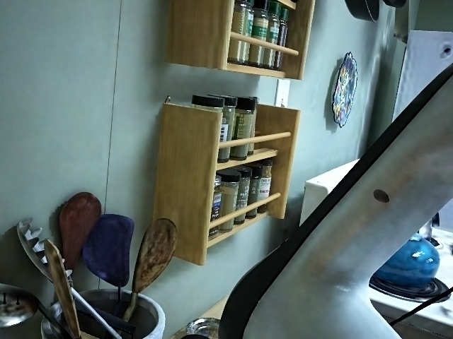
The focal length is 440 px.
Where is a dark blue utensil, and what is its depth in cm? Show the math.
Pixel: (114, 251)
Endpoints: (85, 262), (129, 266)
Apparent span = √((129 − 85)² + (266 − 262)²) = 44 px
Real span ≈ 5.6 cm
Distance from the camera = focal length × real span / apparent span = 440 × 5.6 / 44 = 56.0 cm
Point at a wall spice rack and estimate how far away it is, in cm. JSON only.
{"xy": [186, 146], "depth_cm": 63.2}
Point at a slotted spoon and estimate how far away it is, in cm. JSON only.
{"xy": [13, 300], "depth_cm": 41.6}
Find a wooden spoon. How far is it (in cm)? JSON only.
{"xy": [151, 248], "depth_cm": 57.7}
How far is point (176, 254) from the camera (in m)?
0.67
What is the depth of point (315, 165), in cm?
136.9
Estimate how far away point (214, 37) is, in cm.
58.6
